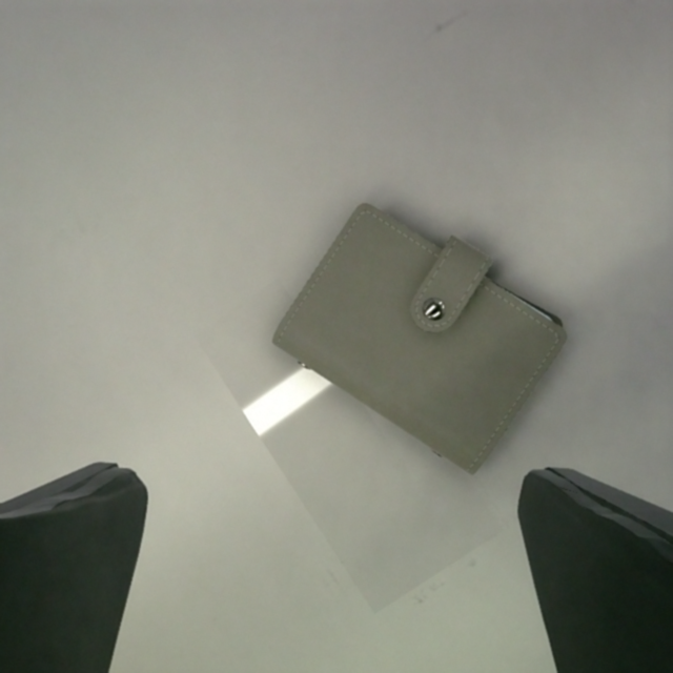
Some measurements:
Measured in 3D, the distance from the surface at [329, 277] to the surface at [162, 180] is 10.2cm.
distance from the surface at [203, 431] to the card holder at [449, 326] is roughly 12.7cm
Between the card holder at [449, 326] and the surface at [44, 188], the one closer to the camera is the card holder at [449, 326].
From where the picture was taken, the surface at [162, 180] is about 37.9cm away.
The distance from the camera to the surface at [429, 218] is 36.0cm.
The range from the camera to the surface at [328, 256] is 34.2cm.
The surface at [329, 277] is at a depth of 34.1cm.
